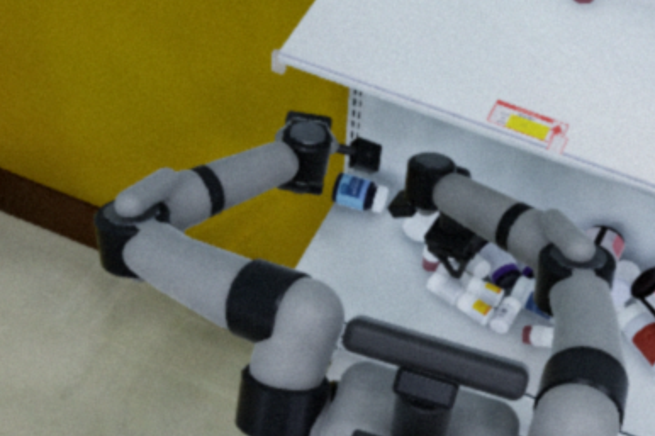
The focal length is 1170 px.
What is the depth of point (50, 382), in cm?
253.5
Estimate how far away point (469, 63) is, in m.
1.418
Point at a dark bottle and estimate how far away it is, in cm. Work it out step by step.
Pixel: (358, 197)
Opposite edges: (334, 186), (374, 197)
Size in the image = √((374 - 334)² + (197 - 186)²) = 41 px
Physical size ≈ 6.8 cm
Depth = focal length · physical size / size in the image = 1170 · 6.8 / 41 = 194.0 cm
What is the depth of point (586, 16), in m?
1.475
